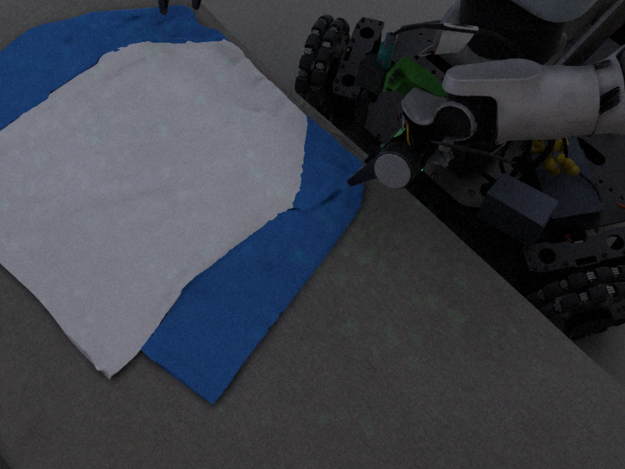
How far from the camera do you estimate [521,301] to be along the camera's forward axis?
86.0 cm

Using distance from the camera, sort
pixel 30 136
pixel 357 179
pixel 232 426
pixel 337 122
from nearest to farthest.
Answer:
1. pixel 232 426
2. pixel 357 179
3. pixel 30 136
4. pixel 337 122

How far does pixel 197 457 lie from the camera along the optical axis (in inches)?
29.53

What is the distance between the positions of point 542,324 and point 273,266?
0.308 meters

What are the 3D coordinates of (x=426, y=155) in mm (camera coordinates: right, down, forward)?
(113, -79, 753)

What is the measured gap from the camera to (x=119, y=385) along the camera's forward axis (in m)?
0.784

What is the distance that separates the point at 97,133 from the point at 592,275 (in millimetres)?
671

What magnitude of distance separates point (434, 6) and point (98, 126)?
80.2 cm

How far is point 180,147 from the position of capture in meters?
0.907

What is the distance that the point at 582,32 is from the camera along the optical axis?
1068mm

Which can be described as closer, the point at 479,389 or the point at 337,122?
the point at 479,389

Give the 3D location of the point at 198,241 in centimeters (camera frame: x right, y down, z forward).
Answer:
(-12.7, 0.7, 84.5)

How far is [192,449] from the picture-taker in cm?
75.3

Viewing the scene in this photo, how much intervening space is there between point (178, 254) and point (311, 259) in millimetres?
148

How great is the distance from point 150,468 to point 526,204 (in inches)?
23.95

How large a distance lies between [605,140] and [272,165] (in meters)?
0.582

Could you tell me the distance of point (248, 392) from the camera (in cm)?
77.3

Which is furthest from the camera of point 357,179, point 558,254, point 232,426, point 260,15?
point 260,15

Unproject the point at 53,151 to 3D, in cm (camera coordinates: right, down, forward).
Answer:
(-31.1, -9.9, 90.7)

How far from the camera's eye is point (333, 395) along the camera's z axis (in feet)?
2.529

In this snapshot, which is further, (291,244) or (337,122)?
(337,122)

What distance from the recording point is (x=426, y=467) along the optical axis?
74.2 centimetres

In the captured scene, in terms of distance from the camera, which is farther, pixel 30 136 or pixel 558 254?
pixel 558 254
